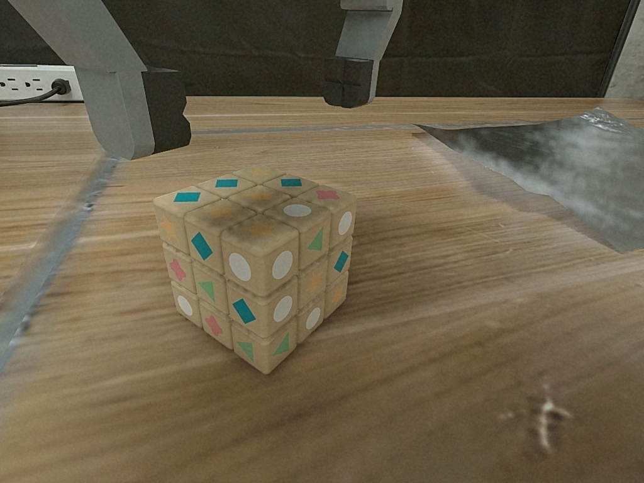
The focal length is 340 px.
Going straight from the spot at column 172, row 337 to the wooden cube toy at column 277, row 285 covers 6.2 cm.
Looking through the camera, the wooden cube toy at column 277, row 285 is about 11.1 cm away.
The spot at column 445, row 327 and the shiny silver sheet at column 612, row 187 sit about 28.9 cm from each other.
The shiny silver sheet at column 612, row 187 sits 32.1 cm from the camera.
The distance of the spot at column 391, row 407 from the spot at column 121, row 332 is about 11.3 cm.
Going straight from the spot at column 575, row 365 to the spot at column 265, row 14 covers 67.9 cm.
